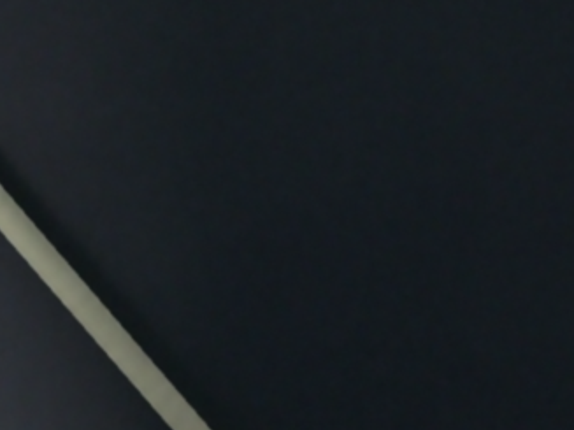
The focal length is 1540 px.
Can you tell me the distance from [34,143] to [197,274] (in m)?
0.01

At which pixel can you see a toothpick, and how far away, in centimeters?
(146, 378), 8.2 centimeters

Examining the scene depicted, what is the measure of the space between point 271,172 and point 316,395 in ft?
0.04

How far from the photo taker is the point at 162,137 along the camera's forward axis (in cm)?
8.2

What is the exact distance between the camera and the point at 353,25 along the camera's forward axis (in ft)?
0.26

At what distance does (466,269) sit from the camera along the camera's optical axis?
83 mm

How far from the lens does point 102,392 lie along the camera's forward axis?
85mm

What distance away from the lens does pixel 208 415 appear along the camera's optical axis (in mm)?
85

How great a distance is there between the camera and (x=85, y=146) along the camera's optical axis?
8.2 cm

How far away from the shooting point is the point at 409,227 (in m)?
0.08

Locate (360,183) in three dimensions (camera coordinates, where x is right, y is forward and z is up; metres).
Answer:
(0.004, 0.082, 0.002)

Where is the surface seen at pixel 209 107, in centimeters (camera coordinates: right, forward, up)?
(-0.4, 8.1, 0.6)

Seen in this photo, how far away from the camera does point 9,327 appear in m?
0.08
